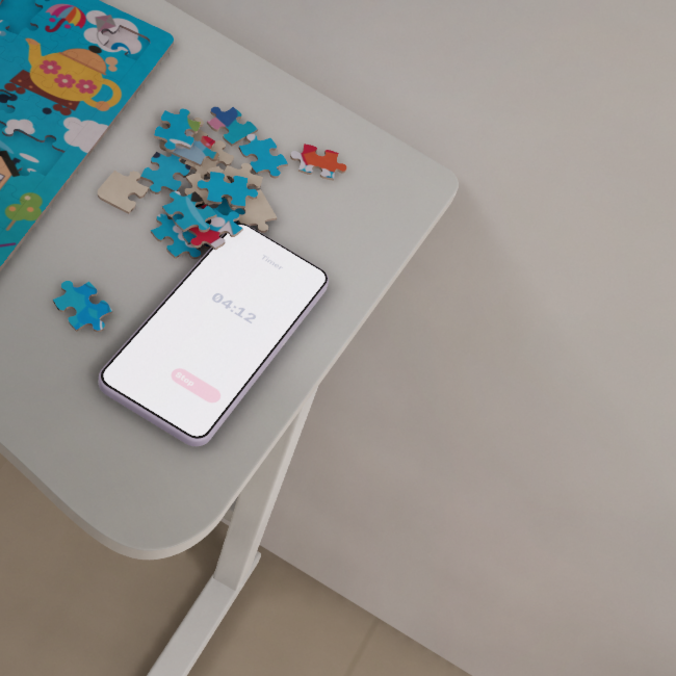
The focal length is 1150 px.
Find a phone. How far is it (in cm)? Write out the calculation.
Location: (176, 371)
Edge pixels: (167, 296), (264, 371)
Span in the image = √((264 - 167)² + (371 - 296)²) = 123 px
Real span ≈ 8.2 cm
Distance from the camera = focal length · real span / span in the image = 1150 · 8.2 / 123 = 76.7 cm
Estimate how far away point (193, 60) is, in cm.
89.4
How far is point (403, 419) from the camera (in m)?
1.18
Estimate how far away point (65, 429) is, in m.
0.71
